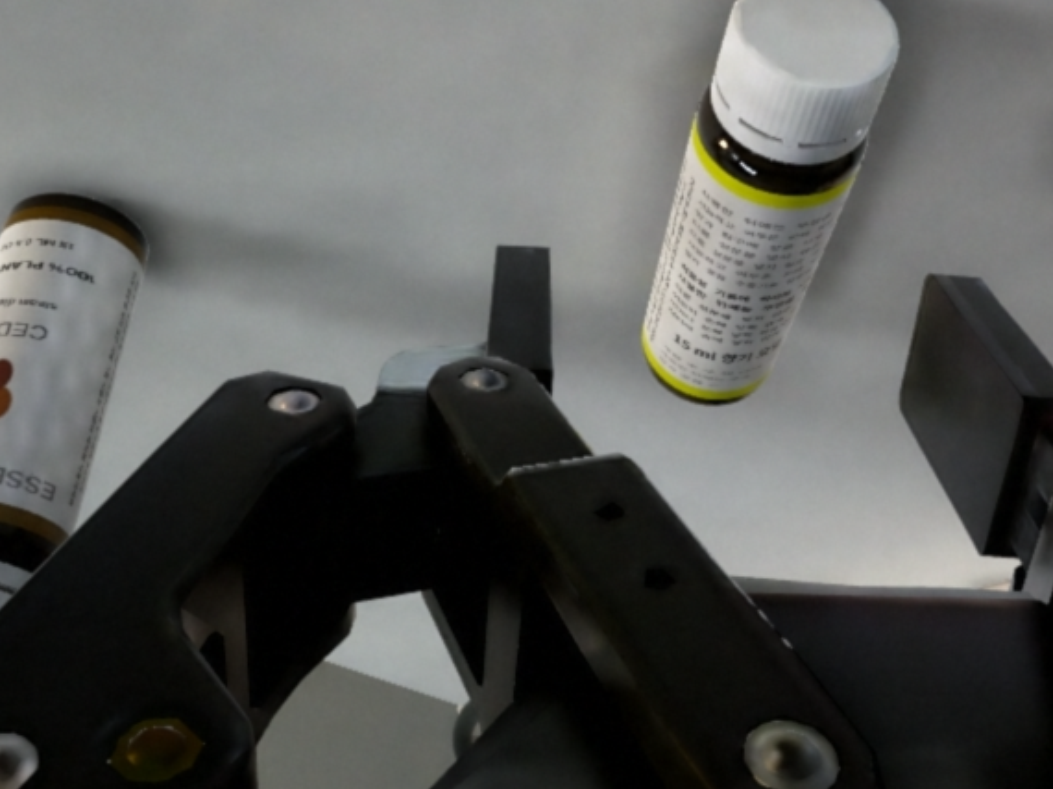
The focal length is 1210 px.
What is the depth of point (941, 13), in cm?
16.4
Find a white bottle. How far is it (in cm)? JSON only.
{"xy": [756, 207], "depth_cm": 16.4}
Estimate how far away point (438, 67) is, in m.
0.176
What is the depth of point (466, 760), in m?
0.084
